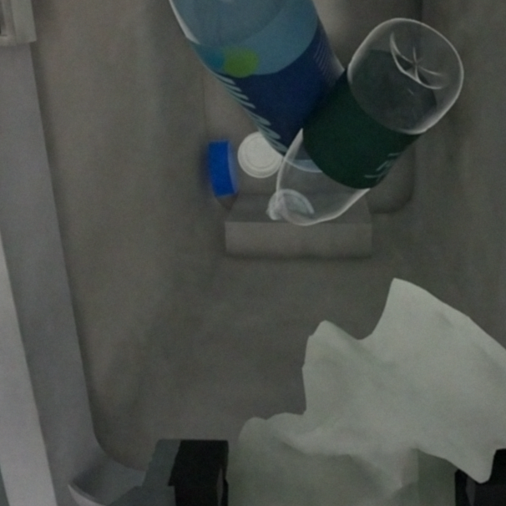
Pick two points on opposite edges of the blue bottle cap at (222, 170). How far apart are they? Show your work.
Real span ≈ 3.9 cm
Endpoints: (219, 140), (226, 195)
Apparent span = √((226 − 219)² + (195 − 140)²) = 55 px
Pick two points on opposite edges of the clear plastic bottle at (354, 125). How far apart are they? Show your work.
Real span ≈ 5.3 cm
Endpoints: (321, 100), (399, 159)
Apparent span = √((399 − 321)² + (159 − 100)²) = 98 px
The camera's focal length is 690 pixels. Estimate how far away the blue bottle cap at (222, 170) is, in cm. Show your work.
Distance = focal length × real span / apparent span = 690 × 3.9 / 55 = 48.9 cm
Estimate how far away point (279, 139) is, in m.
0.434
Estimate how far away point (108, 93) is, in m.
0.286
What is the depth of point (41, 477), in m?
0.208
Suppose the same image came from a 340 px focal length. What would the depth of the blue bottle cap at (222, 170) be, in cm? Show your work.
Distance = focal length × real span / apparent span = 340 × 3.9 / 55 = 24.1 cm
